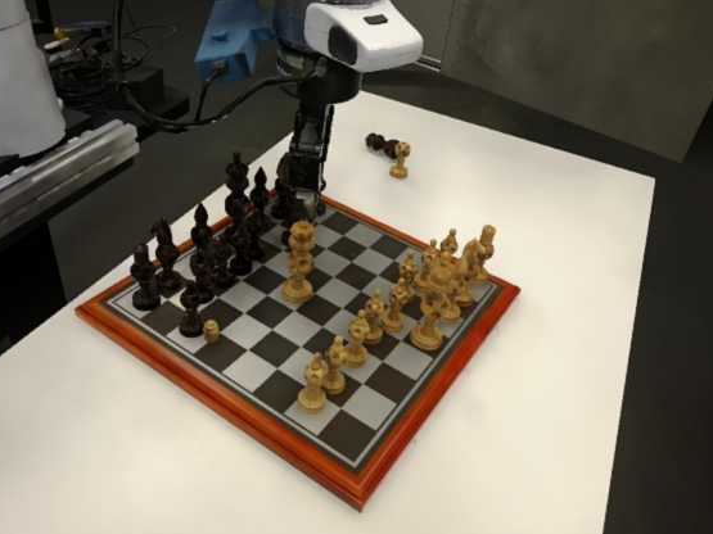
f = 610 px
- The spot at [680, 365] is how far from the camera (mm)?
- About 1802 mm
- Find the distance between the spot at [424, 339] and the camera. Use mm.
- About 661 mm
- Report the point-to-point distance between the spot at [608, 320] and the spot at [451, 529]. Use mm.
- About 370 mm
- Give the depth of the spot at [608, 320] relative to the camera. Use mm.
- About 770 mm
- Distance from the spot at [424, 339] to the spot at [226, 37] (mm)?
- About 360 mm
